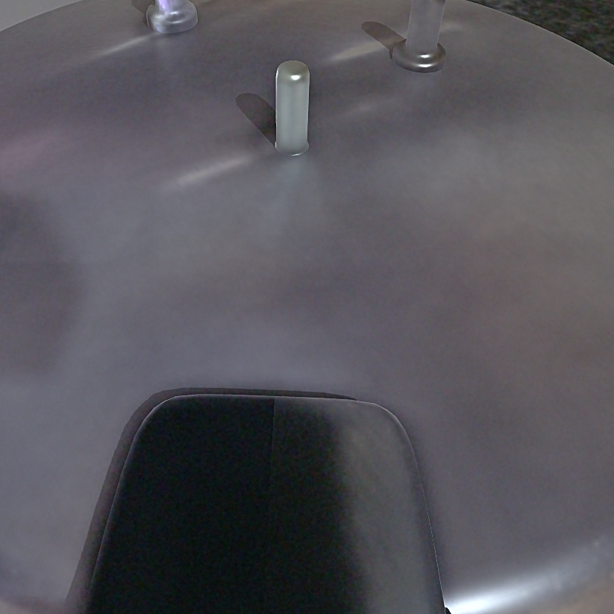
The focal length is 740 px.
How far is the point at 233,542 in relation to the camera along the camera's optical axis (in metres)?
0.098

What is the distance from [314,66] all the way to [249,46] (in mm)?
20

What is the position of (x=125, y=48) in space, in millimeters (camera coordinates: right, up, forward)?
(-48, 68, 197)

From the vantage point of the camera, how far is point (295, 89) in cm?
15.2

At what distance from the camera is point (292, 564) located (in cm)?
9.6

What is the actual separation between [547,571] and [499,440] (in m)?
0.022

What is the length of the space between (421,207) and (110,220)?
6.4cm

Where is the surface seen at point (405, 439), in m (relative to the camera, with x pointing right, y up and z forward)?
(0.015, -0.020, 0.112)

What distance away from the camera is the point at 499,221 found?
15.4cm

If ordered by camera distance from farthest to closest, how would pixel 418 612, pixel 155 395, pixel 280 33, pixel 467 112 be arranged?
1. pixel 280 33
2. pixel 467 112
3. pixel 155 395
4. pixel 418 612

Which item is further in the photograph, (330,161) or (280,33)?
(280,33)

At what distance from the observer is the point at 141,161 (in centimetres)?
16.1

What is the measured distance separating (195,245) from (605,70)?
0.439ft

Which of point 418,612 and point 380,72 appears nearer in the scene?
point 418,612

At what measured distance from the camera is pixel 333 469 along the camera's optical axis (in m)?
0.105

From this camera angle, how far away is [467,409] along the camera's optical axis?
126 millimetres

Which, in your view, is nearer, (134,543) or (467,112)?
(134,543)

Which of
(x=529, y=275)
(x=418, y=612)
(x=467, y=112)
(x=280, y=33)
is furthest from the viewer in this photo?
(x=280, y=33)

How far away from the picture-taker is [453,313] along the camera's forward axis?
137 millimetres

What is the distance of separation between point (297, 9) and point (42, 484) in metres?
0.159

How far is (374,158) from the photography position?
0.166 m

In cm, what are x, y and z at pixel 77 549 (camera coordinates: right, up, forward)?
(-3.5, -3.6, 10.9)
